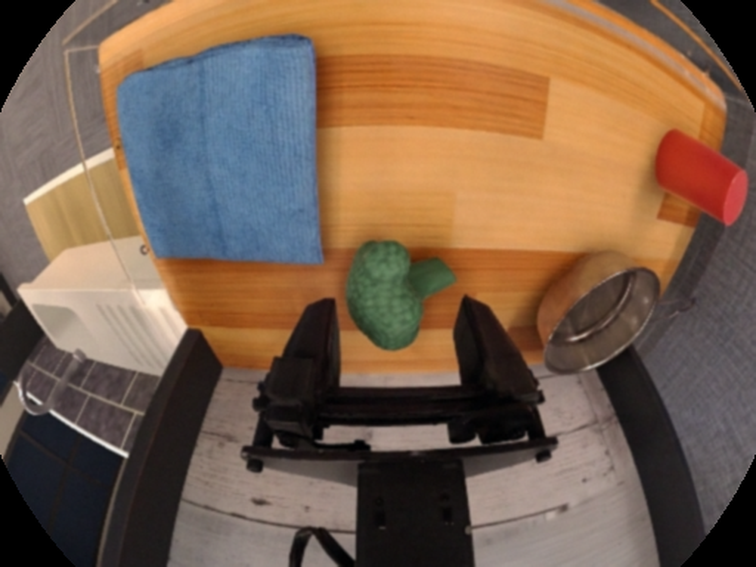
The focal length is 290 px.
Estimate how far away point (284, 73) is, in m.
0.083
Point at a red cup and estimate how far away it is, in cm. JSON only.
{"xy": [677, 176], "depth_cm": 8.6}
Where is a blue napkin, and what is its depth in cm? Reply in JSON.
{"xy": [223, 149], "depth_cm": 10.0}
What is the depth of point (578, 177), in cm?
11.4
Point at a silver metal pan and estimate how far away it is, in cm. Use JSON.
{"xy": [595, 284], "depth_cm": 12.0}
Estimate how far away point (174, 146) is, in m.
0.096
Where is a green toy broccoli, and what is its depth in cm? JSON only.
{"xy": [380, 306], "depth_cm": 10.8}
